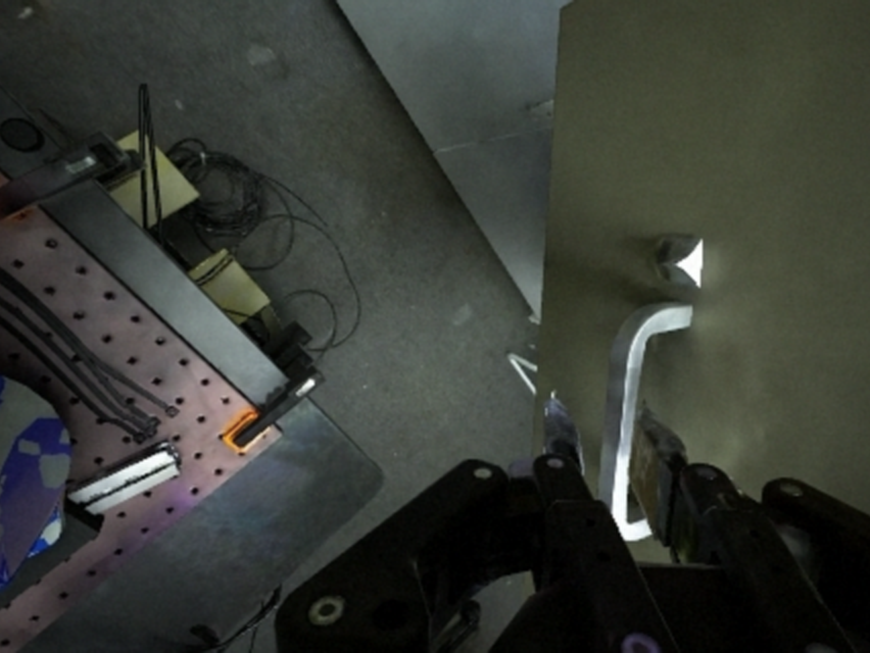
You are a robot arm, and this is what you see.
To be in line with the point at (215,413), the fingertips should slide 30.6 cm left.
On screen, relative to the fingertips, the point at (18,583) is lower.
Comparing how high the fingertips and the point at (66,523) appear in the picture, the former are higher.
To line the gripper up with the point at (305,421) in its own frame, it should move 24.6 cm left and 13.7 cm down.
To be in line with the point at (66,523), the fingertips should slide 37.4 cm left.
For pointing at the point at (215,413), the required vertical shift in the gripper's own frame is down.
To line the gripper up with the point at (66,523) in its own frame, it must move 15.8 cm down.
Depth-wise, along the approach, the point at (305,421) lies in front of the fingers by 31.2 cm.
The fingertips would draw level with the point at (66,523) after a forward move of 16.8 cm.
